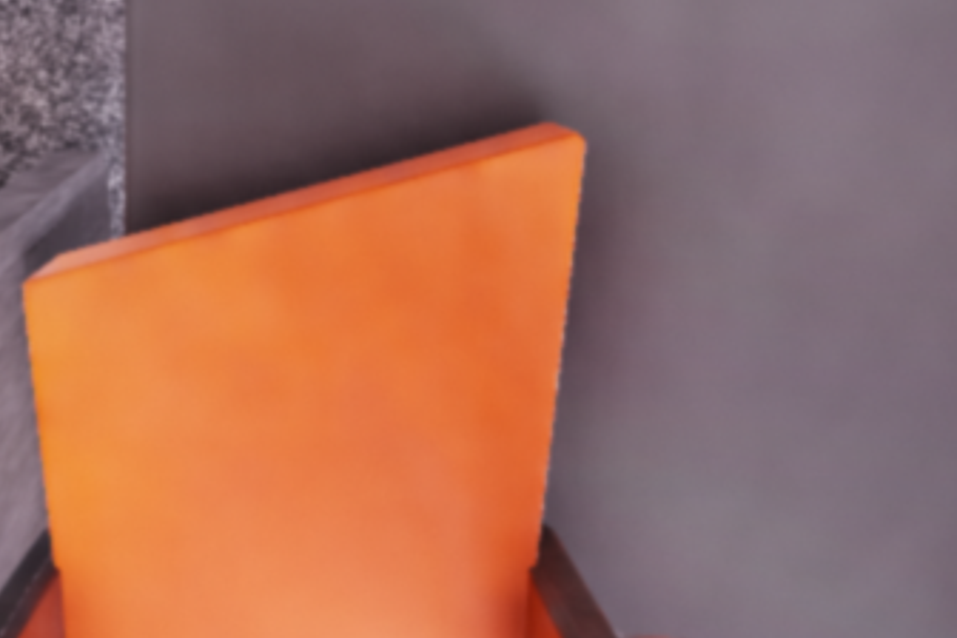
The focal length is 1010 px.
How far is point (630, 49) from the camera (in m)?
0.126
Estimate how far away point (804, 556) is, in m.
0.145
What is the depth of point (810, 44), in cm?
12.6
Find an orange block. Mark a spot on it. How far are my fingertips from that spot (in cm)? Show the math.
Where the fingertips would meet: at (300, 580), depth ≈ 14.3 cm
Orange block: at (400, 334), depth ≈ 11.6 cm
Ahead = object depth − fingertip depth = 11.6 − 14.3 = -2.7 cm
Right of the fingertips ≈ 1.2 cm
Down from the fingertips ≈ -3.7 cm
Distance = √(ahead² + right² + down²) = √((-2.7)² + 1.2² + (-3.7)²) = 4.7 cm
